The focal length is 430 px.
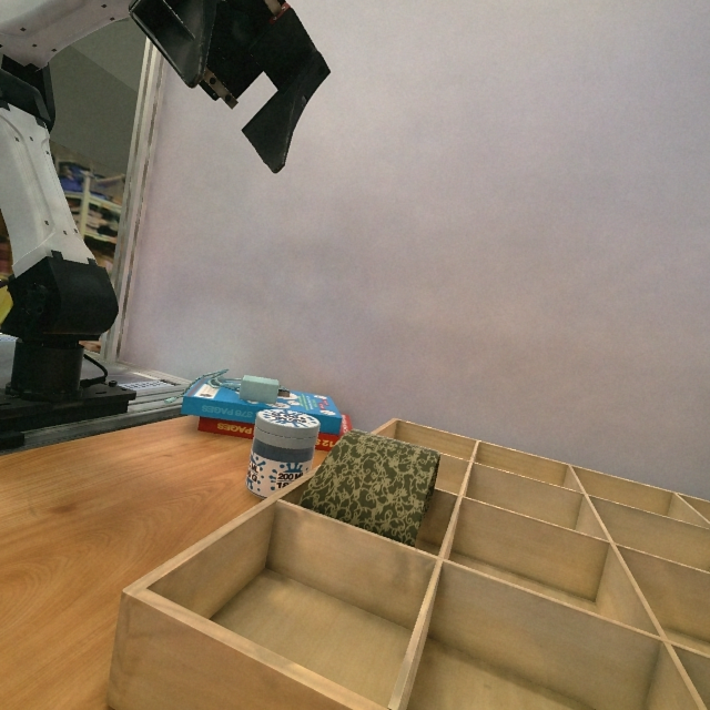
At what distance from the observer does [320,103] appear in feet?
2.297

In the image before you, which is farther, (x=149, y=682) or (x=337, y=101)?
(x=337, y=101)

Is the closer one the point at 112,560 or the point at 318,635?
the point at 318,635

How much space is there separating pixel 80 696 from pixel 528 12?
32.63 inches

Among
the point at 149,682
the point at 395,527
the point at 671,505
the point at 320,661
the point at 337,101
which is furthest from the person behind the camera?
the point at 337,101

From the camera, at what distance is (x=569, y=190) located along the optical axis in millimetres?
582

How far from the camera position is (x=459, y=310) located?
633 mm

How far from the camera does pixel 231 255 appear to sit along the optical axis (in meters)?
0.762

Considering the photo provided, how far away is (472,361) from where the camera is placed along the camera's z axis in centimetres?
62.9

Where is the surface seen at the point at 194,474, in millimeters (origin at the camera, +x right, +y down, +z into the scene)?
(-154, 114, 408)

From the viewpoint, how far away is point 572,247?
0.582 m

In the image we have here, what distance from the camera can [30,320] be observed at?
421 mm

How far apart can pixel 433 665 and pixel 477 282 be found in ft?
1.648

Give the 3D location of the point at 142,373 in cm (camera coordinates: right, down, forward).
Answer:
(-38.7, 3.3, 77.4)

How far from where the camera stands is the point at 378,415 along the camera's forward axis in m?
0.678

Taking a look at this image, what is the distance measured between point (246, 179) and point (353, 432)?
0.601 m

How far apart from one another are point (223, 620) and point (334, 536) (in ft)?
0.241

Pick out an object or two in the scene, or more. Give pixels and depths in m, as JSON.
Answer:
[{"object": "mint green charger", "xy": [263, 387], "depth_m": 0.543}]
